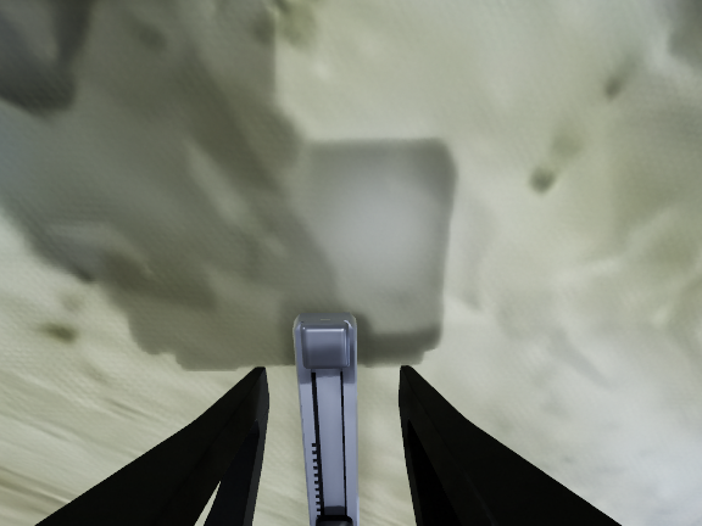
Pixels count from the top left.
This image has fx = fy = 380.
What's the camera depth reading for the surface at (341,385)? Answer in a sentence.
The scene depth at the surface at (341,385) is 13.4 centimeters.
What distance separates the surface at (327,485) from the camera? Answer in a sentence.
The surface at (327,485) lies at roughly 15.4 centimeters from the camera.
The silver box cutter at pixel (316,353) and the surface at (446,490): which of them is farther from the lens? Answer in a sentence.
Measured from the camera, the farther of the silver box cutter at pixel (316,353) and the surface at (446,490) is the silver box cutter at pixel (316,353).
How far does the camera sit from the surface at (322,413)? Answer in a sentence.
The camera sees the surface at (322,413) at a depth of 14.0 centimeters.
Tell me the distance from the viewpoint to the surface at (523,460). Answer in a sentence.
In this image, the depth of the surface at (523,460) is roughly 6.2 centimeters.
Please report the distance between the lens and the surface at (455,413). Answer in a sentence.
Relative to the camera, the surface at (455,413) sits at a depth of 7.9 centimeters.
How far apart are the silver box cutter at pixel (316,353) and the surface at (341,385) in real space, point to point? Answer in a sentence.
The distance from the silver box cutter at pixel (316,353) to the surface at (341,385) is 1.9 centimeters.
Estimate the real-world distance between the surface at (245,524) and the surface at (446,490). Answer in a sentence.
The 3D distance between the surface at (245,524) and the surface at (446,490) comes to 5.0 centimeters.
